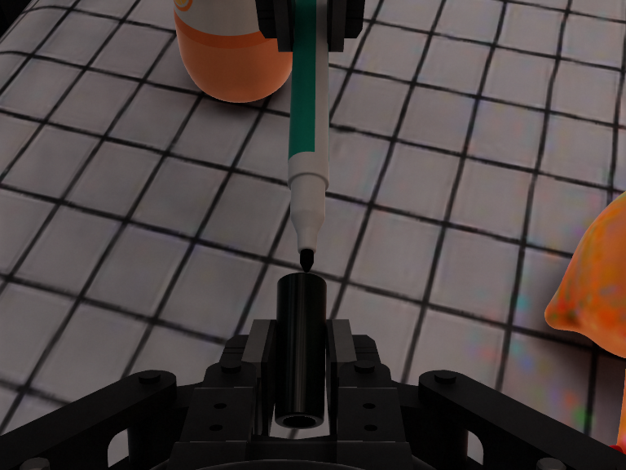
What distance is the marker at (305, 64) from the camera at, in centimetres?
25.9
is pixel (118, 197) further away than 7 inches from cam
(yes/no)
Yes.
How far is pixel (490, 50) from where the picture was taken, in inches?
16.7
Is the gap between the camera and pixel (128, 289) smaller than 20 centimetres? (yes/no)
No.
